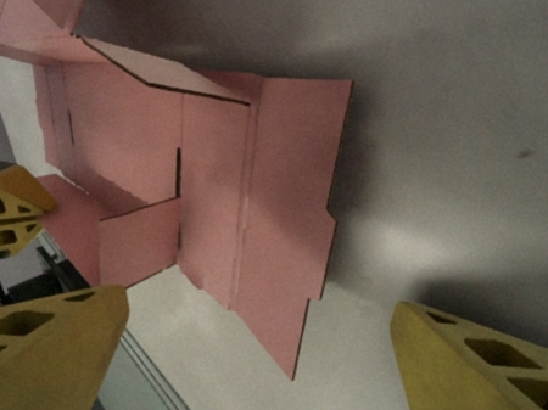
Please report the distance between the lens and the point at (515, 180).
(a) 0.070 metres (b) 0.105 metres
(a) 0.070 metres

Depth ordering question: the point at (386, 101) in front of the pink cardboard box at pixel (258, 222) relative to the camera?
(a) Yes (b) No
(a) Yes

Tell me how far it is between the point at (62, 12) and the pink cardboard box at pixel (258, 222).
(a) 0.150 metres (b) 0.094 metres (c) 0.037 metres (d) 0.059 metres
(b) 0.094 metres

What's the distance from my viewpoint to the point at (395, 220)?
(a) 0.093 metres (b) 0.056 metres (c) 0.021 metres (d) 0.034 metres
(a) 0.093 metres

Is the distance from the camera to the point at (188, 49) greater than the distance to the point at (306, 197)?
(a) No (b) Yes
(b) Yes

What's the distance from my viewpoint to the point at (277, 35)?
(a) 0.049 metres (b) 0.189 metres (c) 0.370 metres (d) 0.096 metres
(d) 0.096 metres

